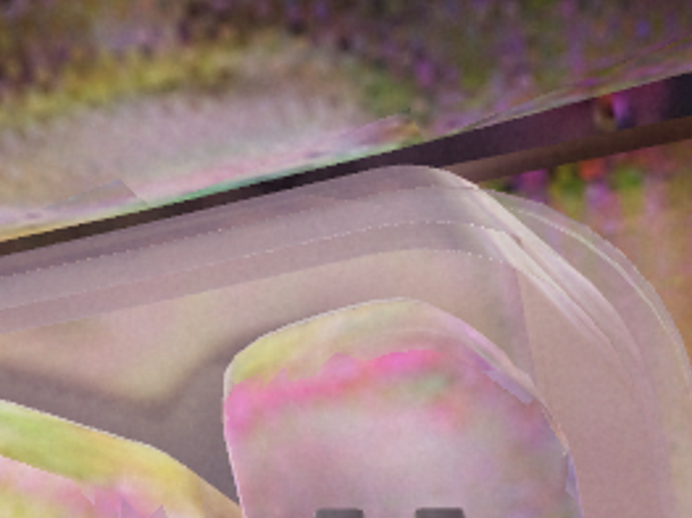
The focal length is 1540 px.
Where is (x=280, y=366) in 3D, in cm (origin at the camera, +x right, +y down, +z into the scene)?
(-0.8, 1.2, 17.7)

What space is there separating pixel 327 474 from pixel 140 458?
27mm

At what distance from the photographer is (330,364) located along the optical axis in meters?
0.174

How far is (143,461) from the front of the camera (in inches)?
7.35

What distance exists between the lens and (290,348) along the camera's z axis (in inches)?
7.12

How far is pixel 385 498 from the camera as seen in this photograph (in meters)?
0.172

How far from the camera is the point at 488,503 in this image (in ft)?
0.562

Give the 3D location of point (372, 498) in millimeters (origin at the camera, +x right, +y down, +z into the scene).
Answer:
(3, 27, 173)

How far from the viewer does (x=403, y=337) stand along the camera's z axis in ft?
0.570

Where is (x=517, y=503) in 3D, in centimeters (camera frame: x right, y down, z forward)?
(1.9, 2.7, 17.1)

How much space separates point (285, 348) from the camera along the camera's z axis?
18.1cm

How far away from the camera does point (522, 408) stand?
0.171 metres

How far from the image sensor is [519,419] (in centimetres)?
17.1
